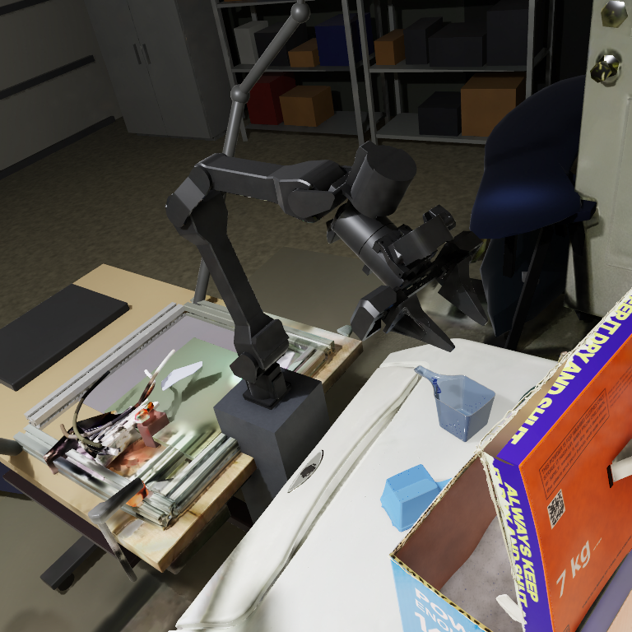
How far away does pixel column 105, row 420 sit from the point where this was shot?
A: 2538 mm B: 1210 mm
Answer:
B: 1210 mm
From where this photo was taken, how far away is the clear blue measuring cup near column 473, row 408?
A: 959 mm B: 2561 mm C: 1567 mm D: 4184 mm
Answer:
A: 959 mm
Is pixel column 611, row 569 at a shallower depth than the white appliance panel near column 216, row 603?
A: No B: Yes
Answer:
B: Yes
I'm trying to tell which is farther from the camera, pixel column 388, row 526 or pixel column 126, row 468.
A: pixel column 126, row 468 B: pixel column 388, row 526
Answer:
A: pixel column 126, row 468
